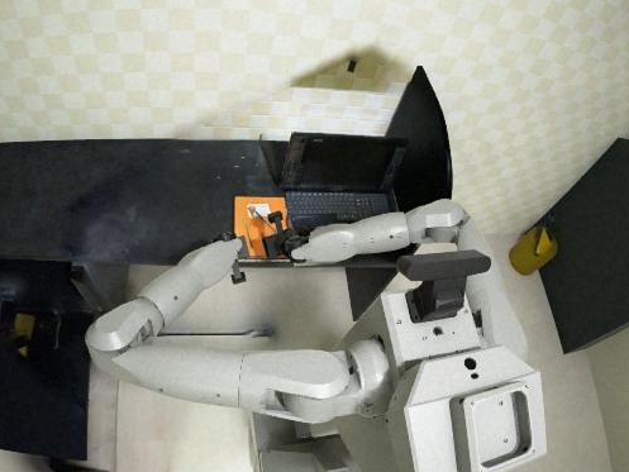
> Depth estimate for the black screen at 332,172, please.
About 1.68 meters.
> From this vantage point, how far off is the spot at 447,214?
About 1.11 meters.
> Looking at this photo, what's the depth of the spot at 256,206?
About 1.61 meters.
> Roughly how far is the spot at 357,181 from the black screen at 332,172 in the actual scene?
About 0.13 meters.
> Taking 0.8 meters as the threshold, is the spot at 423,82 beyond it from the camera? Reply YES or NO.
YES.
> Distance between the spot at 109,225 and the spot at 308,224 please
About 0.78 meters.
